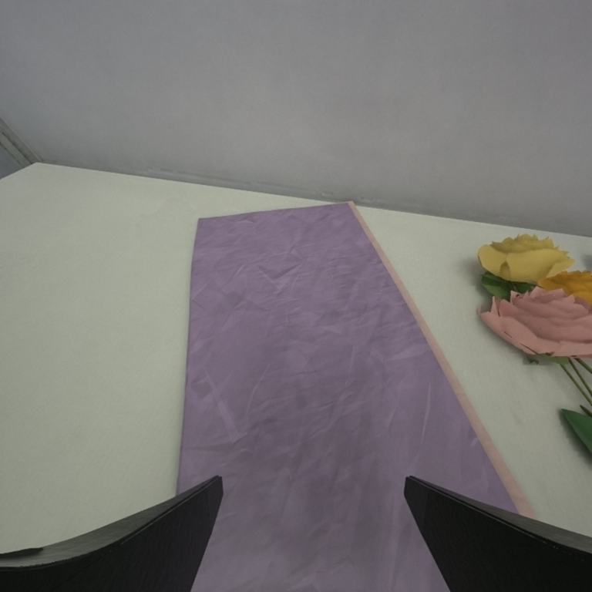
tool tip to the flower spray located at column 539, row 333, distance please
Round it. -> Around 23 cm
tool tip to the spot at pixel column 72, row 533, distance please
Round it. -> Around 17 cm
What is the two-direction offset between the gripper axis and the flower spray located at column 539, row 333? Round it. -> Right by 21 cm, then up by 3 cm
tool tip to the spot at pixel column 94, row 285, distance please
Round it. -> Around 31 cm
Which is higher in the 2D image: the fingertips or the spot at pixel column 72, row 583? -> The fingertips
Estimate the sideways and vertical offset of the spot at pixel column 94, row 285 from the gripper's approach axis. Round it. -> Left by 25 cm, then up by 6 cm
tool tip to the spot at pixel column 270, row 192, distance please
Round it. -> Around 42 cm
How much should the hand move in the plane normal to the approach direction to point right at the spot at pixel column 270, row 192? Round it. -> Left by 6 cm, then up by 22 cm
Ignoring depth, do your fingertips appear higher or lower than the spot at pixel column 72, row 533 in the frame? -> Higher
